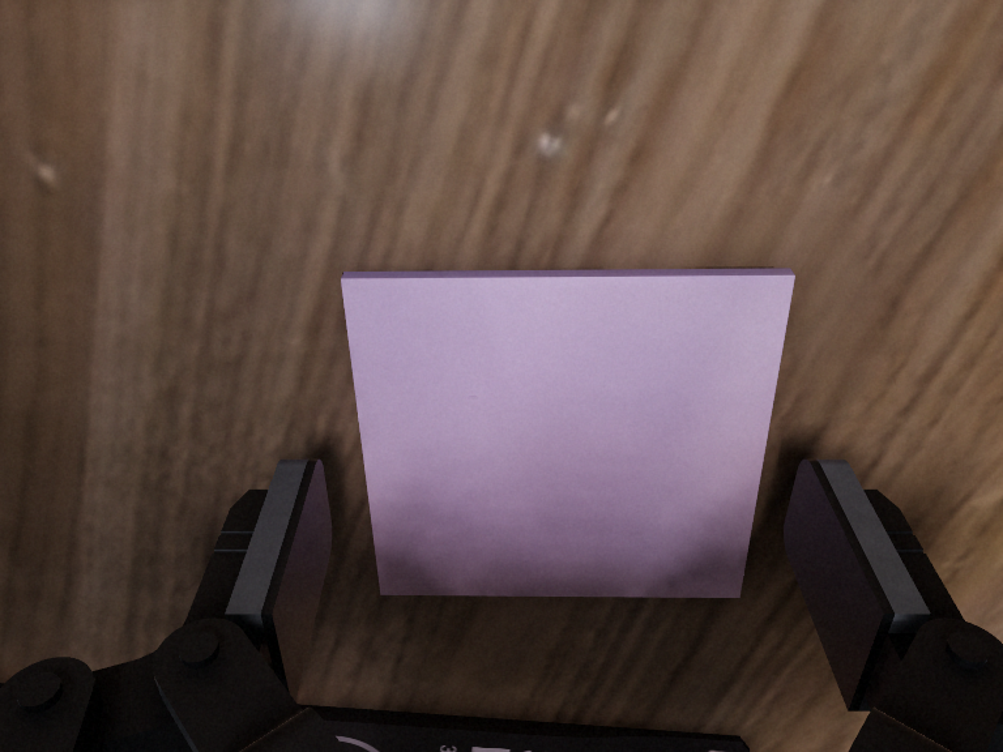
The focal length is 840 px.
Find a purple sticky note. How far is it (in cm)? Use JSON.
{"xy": [657, 444], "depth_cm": 15.9}
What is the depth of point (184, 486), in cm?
17.0
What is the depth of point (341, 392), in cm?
15.7
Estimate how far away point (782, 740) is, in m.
0.22
